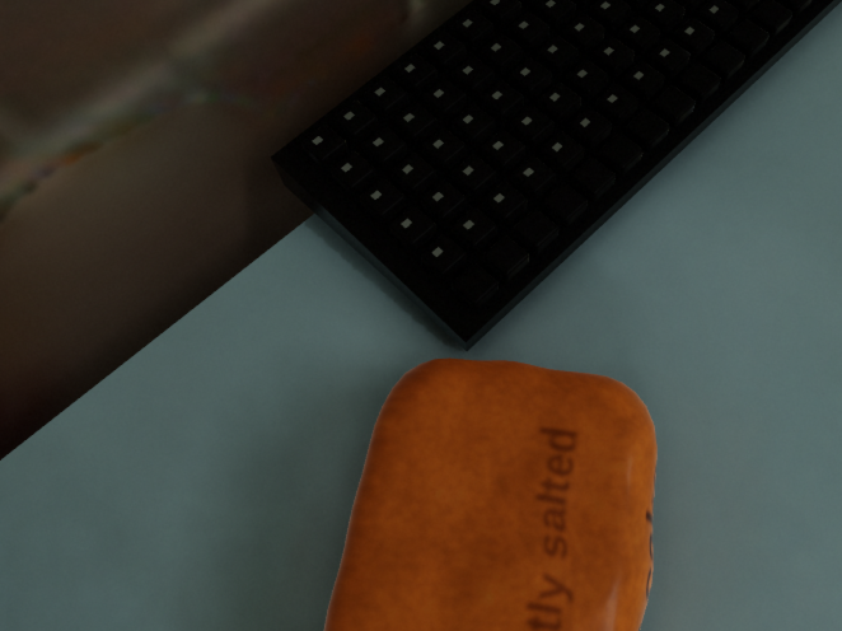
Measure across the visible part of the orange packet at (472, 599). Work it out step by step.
Real size ≈ 9.1 cm
Edges: (336, 577), (640, 627)
Size in the image = √((640 - 336)² + (627 - 577)²) = 308 px
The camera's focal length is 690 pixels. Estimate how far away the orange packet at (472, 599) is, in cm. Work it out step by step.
Distance = focal length · real size / size in the image = 690 · 9.1 / 308 = 20.4 cm
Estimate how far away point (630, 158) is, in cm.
31.5
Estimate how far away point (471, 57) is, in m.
0.328
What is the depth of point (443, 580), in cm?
20.4
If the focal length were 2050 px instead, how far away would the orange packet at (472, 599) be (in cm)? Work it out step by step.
Distance = focal length · real size / size in the image = 2050 · 9.1 / 308 = 60.6 cm
